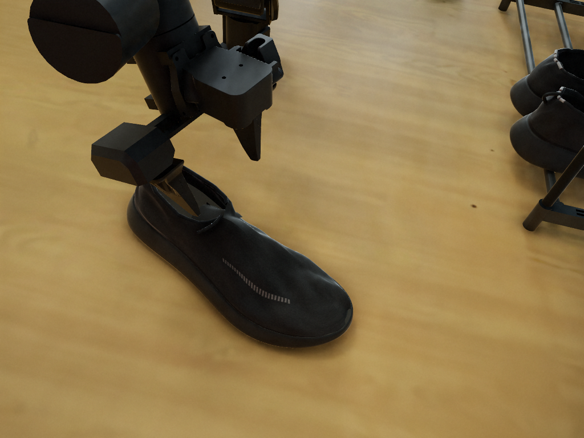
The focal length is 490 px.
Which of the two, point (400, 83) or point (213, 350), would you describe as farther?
point (400, 83)

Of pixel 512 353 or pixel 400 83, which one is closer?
pixel 512 353

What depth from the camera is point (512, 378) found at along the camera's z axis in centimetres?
49.0

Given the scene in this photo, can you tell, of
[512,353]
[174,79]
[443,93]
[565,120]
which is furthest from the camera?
[443,93]

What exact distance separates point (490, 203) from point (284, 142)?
285mm

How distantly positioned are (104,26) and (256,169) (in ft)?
1.182

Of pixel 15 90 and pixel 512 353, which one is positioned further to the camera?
pixel 15 90

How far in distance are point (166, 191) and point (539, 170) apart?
52.9cm

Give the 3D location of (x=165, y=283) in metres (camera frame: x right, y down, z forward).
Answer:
(-0.134, 0.069, 0.515)

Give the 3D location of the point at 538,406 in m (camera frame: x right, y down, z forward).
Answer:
(0.240, 0.183, 0.475)

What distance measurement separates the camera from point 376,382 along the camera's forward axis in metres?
0.473

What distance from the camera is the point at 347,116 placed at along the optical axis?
0.715 m

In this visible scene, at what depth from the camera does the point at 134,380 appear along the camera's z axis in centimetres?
45.0

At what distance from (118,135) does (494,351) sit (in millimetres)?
420

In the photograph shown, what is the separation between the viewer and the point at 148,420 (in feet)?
1.412

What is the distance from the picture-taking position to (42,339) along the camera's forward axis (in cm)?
46.5

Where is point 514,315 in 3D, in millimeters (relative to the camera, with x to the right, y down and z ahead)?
(245, 106, 536)

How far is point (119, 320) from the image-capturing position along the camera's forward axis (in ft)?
1.590

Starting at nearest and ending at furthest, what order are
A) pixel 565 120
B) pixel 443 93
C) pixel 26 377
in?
pixel 26 377
pixel 565 120
pixel 443 93

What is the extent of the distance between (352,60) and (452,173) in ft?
0.893

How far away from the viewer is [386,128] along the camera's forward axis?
708mm

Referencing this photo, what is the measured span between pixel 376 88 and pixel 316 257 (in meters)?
0.342

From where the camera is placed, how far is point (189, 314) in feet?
1.628
